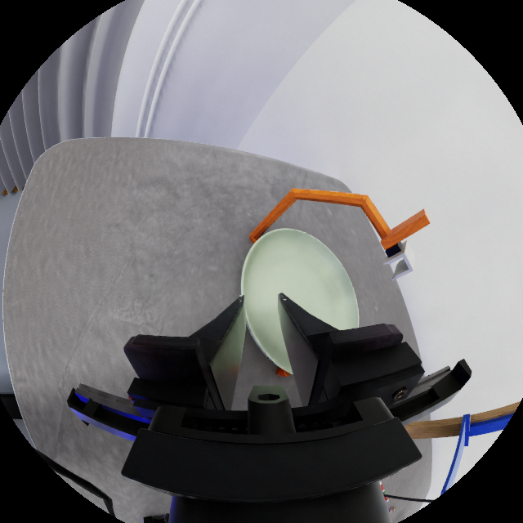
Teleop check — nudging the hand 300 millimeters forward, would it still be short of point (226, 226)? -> No.
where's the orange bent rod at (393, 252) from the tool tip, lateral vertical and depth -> Using the gripper's own axes, the move from the fingertips to the orange bent rod at (393, 252) is 114 millimeters to the right, 26 millimeters up and 24 millimeters forward.
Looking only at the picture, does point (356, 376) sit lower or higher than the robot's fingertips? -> In the picture, point (356, 376) appears lower than the robot's fingertips.
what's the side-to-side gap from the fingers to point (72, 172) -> The left/right displacement of point (72, 172) relative to the tool tip is 245 millimeters to the left.
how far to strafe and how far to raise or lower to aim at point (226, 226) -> Depth aside, aligning with point (226, 226) needs a move of 41 millimeters to the left and 22 millimeters up.
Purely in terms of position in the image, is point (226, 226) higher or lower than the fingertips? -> In the image, point (226, 226) appears higher than the fingertips.
